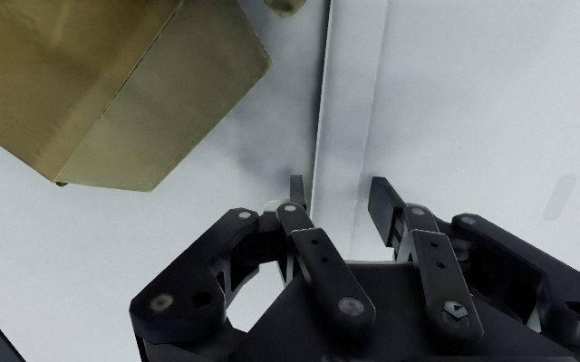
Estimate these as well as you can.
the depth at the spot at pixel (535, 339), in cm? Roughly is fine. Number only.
8
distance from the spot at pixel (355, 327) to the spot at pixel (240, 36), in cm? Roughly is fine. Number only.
10
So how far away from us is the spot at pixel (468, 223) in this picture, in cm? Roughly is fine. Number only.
12
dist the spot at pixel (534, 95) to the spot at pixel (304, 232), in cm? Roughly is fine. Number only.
15
